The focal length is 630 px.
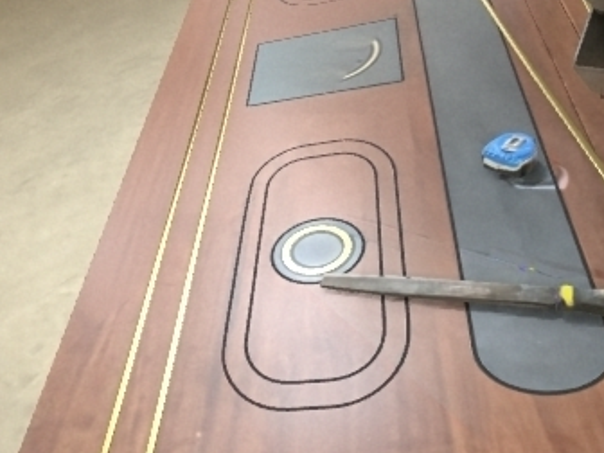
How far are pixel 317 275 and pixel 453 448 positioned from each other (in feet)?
0.933

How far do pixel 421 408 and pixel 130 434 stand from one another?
314 millimetres

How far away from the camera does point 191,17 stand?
1498 mm

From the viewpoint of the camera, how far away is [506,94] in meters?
1.010

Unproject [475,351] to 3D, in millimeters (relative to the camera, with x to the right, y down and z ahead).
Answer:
(181, 134, 661)

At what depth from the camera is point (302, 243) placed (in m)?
0.841

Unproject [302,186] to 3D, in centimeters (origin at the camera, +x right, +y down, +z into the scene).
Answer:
(-0.1, -5.5, 93.6)

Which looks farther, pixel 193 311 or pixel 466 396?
pixel 193 311

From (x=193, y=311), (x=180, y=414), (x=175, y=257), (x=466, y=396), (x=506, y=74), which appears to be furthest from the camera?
(x=506, y=74)

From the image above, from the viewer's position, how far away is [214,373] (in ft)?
2.302

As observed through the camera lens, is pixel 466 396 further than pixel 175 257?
No

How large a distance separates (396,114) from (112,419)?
63.8 centimetres

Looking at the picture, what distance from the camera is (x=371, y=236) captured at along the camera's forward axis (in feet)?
2.710

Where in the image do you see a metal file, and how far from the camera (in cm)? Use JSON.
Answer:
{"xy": [565, 301], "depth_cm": 66.6}

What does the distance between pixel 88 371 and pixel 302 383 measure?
270 mm

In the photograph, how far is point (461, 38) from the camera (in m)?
1.168

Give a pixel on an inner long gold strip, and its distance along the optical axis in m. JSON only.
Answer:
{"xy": [196, 243], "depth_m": 0.880}

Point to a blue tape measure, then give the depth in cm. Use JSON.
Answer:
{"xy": [511, 153], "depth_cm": 84.8}

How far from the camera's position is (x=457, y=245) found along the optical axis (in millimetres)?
784

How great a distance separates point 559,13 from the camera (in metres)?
1.164
